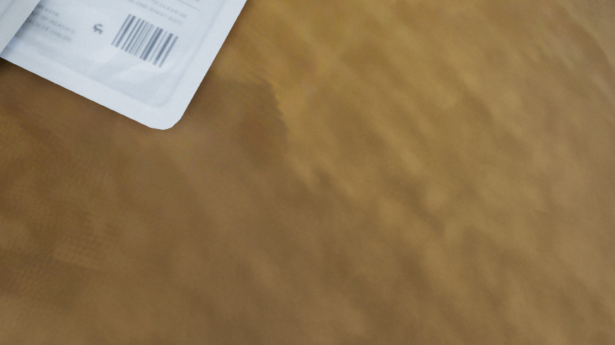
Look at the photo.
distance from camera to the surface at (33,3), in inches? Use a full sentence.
From the viewpoint of this photo, the surface at (33,3) is 8.2 in away.
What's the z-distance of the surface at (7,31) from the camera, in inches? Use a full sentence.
The depth of the surface at (7,31) is 8.1 in.
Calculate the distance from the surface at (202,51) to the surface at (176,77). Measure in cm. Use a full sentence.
Going straight from the surface at (202,51) to the surface at (176,77) covers 1.3 cm.
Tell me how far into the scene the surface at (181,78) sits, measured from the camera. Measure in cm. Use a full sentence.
The z-distance from the camera to the surface at (181,78) is 21.3 cm.
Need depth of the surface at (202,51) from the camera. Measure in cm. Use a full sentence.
From the viewpoint of this photo, the surface at (202,51) is 21.7 cm away.
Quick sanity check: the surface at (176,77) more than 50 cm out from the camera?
No.
